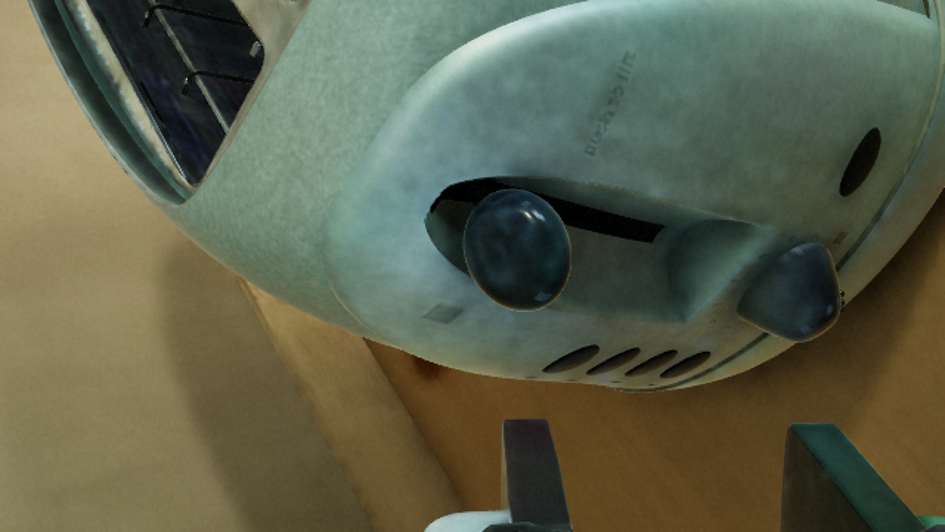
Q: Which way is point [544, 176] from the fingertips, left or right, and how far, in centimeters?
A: left by 1.7 centimeters
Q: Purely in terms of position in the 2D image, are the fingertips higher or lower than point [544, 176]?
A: lower
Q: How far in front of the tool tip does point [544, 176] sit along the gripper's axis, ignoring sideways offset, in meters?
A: 0.043 meters
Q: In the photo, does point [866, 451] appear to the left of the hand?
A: no
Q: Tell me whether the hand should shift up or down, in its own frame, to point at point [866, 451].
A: down
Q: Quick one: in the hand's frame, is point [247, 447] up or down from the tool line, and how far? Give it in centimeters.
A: down by 8.6 centimeters
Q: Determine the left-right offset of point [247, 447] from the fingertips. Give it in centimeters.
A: left by 11.1 centimeters
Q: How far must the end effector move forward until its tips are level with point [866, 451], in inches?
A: 5.2 inches
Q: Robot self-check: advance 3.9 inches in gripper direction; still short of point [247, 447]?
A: yes
